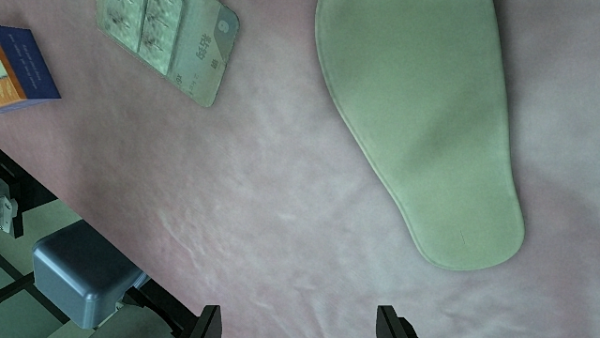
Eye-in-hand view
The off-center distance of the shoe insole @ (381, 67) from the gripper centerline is 6.2 centimeters right.
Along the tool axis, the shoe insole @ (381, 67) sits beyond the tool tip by 8.0 centimeters.
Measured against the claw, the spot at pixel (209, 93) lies left.
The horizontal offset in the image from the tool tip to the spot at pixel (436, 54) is 9.6 centimeters right.
